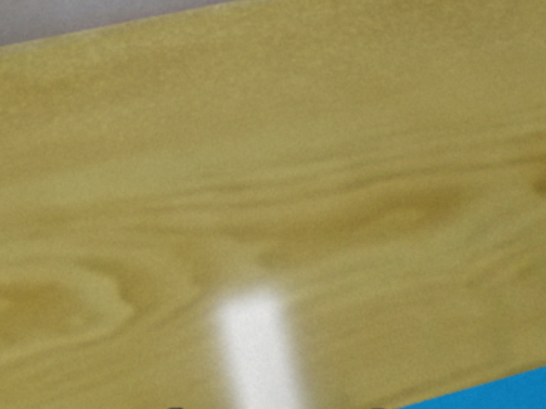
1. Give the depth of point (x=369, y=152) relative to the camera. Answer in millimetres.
About 274 millimeters
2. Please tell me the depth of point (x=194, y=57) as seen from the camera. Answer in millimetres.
About 313 millimeters
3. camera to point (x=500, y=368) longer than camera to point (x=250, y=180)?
No
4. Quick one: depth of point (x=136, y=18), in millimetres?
About 331 millimeters
